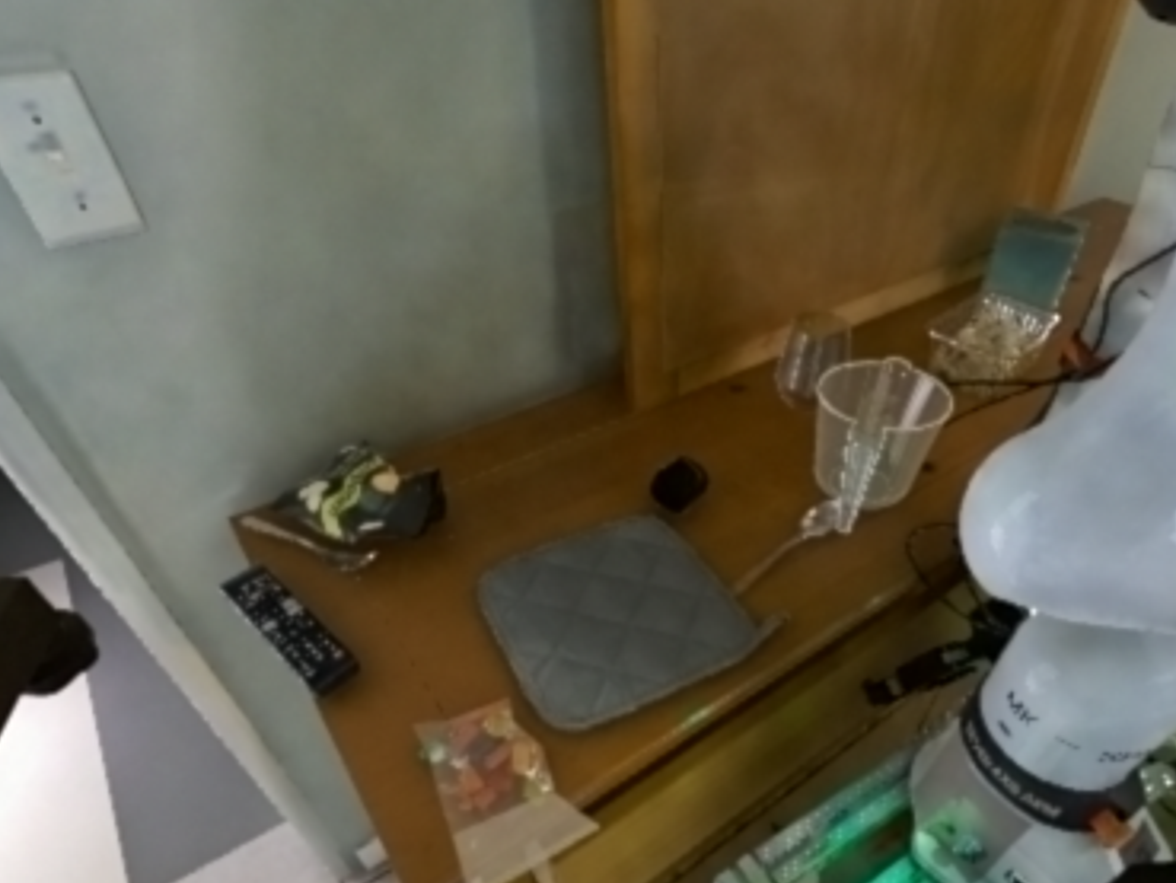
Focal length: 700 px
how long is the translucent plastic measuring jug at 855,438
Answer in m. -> Around 0.161 m, longest side.
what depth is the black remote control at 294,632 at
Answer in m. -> I'd estimate 0.607 m.
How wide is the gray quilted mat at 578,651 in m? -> Something like 0.212 m.
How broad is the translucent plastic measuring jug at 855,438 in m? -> Just about 0.113 m.
